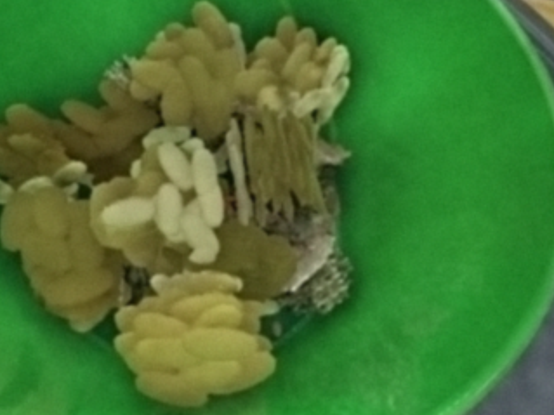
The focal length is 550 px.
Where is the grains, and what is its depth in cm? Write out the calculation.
Location: (212, 337)
Opposite edges: (120, 353), (260, 321)
Apparent size = sqrt((260 - 120)**2 + (353 - 321)**2) = 144 px
True size ~ 3.0 cm
Depth = focal length * true size / apparent size = 550 * 3.0 / 144 = 11.5 cm
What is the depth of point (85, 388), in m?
0.117
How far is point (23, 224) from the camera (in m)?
0.132
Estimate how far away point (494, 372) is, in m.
0.085
